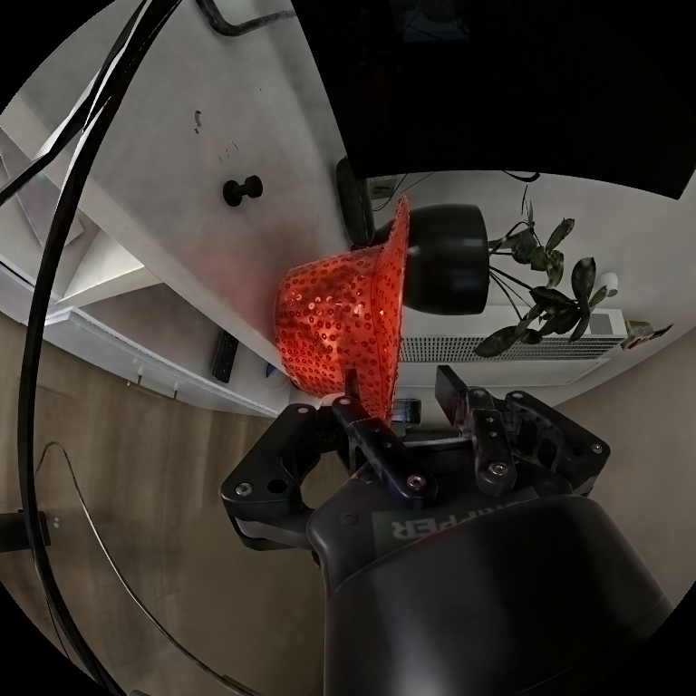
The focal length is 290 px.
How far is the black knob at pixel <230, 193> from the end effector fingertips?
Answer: ~163mm
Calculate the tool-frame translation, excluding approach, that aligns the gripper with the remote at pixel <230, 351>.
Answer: 217mm left, 76mm down
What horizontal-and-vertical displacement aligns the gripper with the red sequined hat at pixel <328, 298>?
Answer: 42mm left, 43mm up
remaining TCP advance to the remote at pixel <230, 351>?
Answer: ~267mm
